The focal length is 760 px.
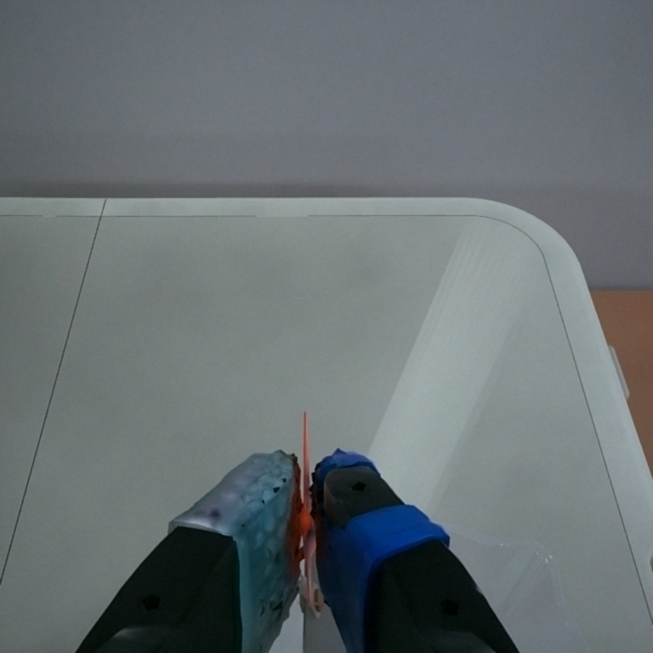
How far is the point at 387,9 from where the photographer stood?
20.92 inches

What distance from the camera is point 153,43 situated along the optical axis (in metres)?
0.55

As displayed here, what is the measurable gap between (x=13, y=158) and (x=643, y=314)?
57.0 centimetres

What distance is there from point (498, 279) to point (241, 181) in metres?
0.30

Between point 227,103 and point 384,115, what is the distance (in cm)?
12.3

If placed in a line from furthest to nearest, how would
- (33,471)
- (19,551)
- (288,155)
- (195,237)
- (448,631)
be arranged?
(288,155) → (195,237) → (33,471) → (19,551) → (448,631)

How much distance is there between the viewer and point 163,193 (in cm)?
64.7

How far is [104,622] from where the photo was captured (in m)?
0.08

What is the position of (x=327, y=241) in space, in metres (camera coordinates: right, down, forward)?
(0.001, -0.048, 0.426)

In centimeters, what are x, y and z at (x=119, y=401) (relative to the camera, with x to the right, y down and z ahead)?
(-9.6, 3.5, 35.2)

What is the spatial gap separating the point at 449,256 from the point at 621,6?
26.1cm

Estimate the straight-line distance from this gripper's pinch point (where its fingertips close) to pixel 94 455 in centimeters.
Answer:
23.4

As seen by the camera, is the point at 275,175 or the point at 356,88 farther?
the point at 275,175

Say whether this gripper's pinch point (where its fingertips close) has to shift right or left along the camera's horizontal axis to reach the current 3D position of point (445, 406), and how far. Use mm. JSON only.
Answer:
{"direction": "right", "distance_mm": 58}

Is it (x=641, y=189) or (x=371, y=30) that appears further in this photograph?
(x=641, y=189)

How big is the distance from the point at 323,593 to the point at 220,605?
2.5cm

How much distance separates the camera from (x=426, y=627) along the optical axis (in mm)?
79

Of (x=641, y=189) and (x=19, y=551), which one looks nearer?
(x=19, y=551)

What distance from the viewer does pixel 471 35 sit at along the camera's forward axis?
1.796 ft

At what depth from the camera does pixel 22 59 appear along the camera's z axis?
0.55 metres

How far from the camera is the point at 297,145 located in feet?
2.02

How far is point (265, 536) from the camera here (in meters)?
0.10

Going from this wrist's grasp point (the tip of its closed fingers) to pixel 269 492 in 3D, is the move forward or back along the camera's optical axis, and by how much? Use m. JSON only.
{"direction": "back", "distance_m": 0.027}

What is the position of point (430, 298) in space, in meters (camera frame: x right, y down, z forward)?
(0.055, -0.015, 0.398)

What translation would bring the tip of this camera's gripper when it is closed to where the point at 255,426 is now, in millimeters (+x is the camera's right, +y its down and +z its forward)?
(-29, 26, 220)

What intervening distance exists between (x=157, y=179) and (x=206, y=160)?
47 mm

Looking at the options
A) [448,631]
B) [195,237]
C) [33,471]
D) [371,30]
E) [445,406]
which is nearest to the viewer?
[448,631]
